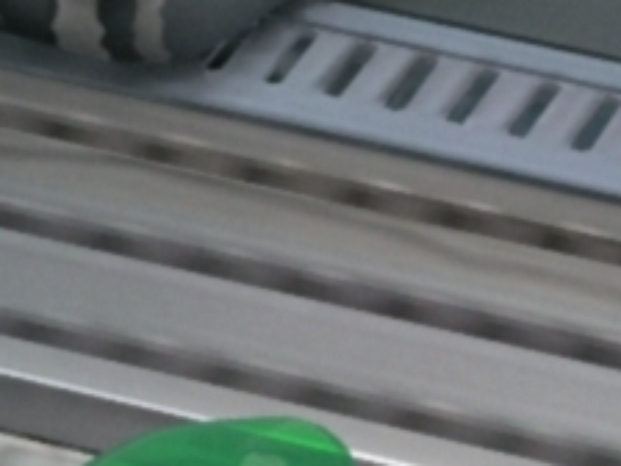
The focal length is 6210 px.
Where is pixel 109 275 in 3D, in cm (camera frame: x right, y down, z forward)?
(-3.2, 0.7, 99.3)

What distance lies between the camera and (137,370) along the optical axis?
3.178ft

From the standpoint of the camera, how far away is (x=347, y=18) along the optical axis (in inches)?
41.90

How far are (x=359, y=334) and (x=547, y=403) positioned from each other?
35 millimetres

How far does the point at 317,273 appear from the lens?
997 mm

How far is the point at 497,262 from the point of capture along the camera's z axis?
100.0 centimetres

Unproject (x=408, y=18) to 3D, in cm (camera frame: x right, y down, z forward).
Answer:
(1.7, -3.7, 106.9)

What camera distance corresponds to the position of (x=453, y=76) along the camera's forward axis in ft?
3.45

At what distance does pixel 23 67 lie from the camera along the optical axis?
104.9cm

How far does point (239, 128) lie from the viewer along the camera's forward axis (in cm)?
103.5

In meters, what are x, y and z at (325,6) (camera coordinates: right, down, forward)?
(0.003, -0.039, 1.067)

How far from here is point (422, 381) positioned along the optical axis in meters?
0.97

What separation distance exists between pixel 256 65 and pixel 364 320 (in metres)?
0.08

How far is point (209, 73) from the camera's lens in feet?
3.44
